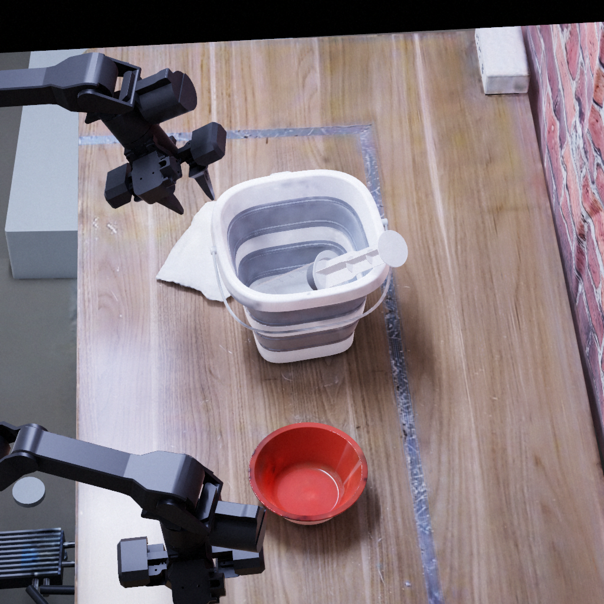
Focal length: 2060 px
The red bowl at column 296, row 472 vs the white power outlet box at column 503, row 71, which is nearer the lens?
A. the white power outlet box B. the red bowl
B
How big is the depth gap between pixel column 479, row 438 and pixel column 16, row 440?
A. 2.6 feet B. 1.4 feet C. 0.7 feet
B
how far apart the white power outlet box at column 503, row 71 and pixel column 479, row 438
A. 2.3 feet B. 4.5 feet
A
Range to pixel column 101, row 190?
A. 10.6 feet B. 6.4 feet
A
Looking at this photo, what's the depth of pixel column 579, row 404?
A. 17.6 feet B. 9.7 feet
B
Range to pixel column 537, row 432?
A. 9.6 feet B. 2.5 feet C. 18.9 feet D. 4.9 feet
A
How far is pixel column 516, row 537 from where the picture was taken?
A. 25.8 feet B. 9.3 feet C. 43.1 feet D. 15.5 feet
B
